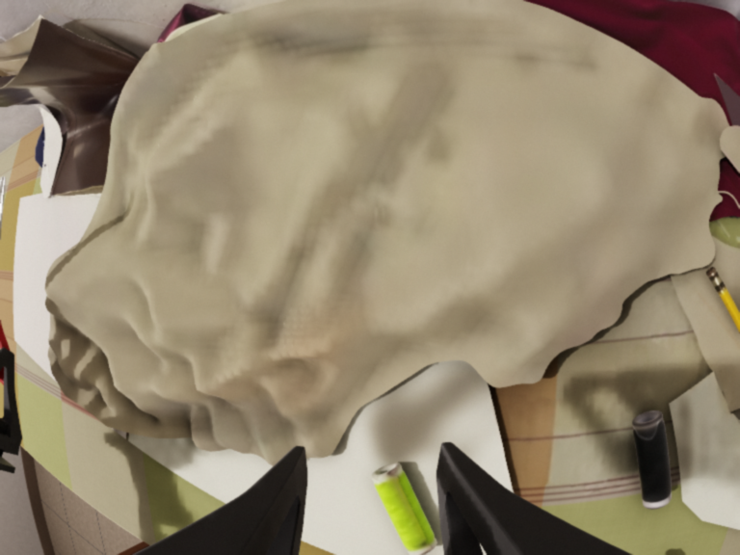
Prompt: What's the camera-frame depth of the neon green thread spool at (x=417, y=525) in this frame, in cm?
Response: 19.8 cm.

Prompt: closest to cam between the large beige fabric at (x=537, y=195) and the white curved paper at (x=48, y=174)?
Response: The large beige fabric.

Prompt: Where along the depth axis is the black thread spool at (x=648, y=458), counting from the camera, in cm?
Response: 16.5 cm.

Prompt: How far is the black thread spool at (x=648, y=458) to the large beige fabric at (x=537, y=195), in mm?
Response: 175 mm.

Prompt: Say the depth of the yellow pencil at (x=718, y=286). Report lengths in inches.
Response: 6.8 in.

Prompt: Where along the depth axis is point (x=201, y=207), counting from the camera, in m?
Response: 0.264 m.

